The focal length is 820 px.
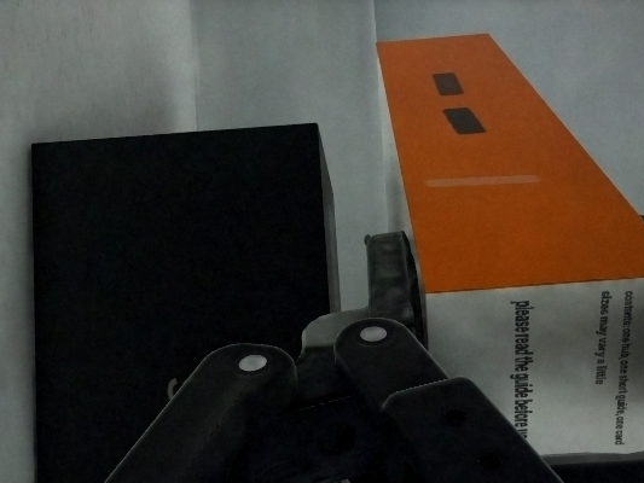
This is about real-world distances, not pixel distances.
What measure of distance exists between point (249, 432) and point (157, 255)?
4.17 inches

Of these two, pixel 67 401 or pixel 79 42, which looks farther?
pixel 79 42

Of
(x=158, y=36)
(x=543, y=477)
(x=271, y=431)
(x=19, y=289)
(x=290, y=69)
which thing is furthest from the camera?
(x=290, y=69)

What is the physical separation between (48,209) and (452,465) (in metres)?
0.153

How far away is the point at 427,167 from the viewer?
18.2cm

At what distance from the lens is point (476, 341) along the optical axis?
5.30 inches

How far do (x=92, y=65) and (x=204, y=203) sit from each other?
92mm

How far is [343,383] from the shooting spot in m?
0.123

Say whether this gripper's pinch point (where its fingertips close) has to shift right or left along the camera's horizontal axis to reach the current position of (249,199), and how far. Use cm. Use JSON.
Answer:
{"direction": "left", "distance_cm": 5.8}

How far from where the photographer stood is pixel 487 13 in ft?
1.518

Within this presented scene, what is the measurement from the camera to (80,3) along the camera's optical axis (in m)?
0.266

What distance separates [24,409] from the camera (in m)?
0.202

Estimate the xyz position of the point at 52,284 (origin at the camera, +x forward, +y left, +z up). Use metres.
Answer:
(0.210, 0.068, -0.011)

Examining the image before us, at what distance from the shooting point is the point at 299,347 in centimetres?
20.5

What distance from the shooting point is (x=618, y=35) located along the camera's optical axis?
1.504 feet

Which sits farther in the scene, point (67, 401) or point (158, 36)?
point (158, 36)

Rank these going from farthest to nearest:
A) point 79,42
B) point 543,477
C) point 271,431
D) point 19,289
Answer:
1. point 79,42
2. point 19,289
3. point 271,431
4. point 543,477

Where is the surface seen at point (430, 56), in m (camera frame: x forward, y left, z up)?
(0.277, -0.037, 0.063)

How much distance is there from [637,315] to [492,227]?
0.031 meters

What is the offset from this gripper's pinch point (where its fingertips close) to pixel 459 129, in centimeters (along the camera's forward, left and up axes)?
(3.2, 0.5, 3.3)

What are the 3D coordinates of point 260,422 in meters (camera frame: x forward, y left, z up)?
(0.113, 0.008, -0.025)

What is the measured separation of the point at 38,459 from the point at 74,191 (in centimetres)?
6.7

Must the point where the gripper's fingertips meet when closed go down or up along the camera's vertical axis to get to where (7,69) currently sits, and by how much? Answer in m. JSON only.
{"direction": "up", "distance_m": 0.048}

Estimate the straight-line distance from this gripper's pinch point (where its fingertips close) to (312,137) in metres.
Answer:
0.066

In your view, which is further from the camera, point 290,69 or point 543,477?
point 290,69

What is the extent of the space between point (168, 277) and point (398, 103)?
0.260ft

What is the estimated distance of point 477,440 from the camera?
0.302ft
